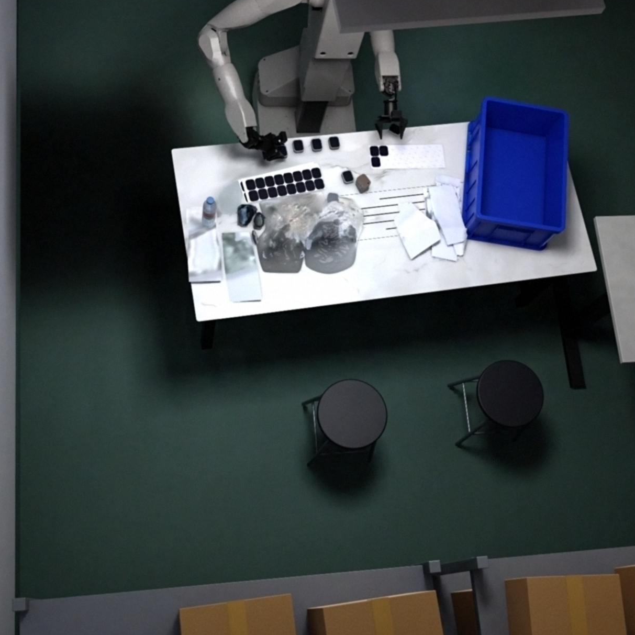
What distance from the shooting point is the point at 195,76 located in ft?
16.909

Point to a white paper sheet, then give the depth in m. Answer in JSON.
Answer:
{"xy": [409, 220], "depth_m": 4.244}

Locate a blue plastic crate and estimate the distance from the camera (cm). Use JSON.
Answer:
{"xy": [528, 185], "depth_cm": 439.6}

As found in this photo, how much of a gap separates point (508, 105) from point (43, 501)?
2768 mm

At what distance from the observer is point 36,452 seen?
445.0 cm

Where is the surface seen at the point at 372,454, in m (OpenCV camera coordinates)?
(0.264, 0.652, 4.548)

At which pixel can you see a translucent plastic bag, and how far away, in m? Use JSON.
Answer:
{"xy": [328, 248], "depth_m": 4.135}

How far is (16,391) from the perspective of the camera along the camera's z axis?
14.567ft

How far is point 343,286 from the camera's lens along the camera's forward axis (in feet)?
13.524

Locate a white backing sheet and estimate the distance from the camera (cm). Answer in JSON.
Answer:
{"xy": [407, 156], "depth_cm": 435.2}

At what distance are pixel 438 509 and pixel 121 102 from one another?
8.732 feet

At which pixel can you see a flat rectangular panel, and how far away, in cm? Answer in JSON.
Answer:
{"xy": [235, 257], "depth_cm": 408.5}

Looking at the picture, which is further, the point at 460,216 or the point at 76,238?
the point at 76,238

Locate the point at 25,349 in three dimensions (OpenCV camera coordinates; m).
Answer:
(-1.398, 0.153, 4.584)

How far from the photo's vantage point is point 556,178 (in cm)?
425.3

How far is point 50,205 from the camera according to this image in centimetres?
481.8

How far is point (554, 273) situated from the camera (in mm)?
4287

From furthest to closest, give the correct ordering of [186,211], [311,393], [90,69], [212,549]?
[90,69]
[311,393]
[212,549]
[186,211]

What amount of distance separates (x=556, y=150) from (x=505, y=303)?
0.985m

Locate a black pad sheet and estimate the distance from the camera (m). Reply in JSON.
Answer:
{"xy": [273, 181], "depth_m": 4.214}

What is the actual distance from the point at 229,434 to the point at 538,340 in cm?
168.2

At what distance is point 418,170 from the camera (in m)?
4.342

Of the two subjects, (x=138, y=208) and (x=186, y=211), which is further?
(x=138, y=208)
